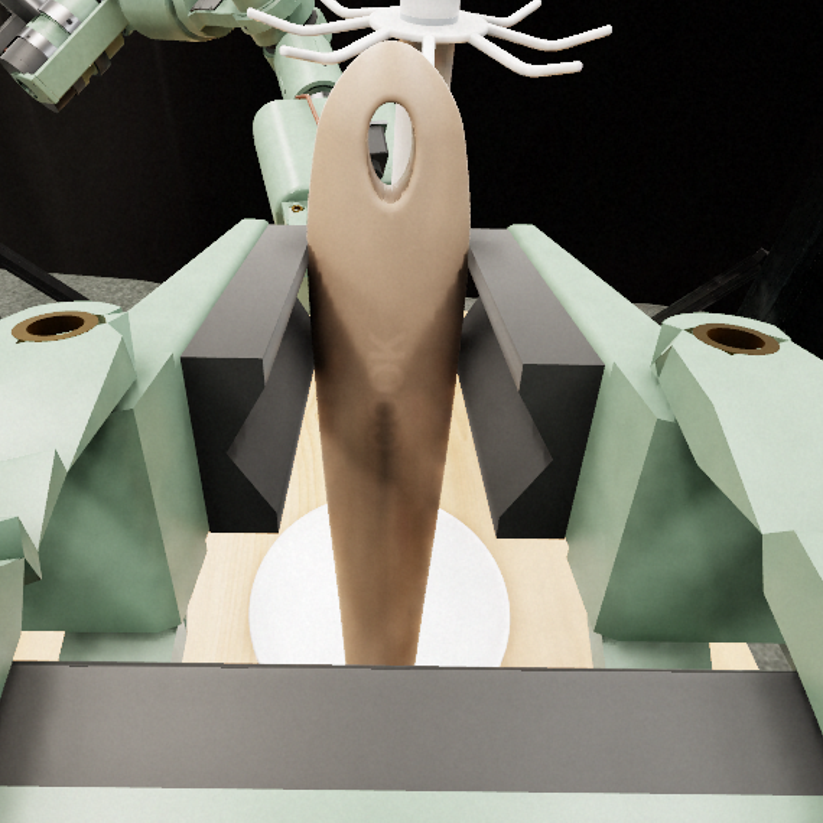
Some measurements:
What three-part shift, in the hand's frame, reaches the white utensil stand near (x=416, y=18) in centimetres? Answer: right by 1.0, then up by 4.5, then forward by 12.7
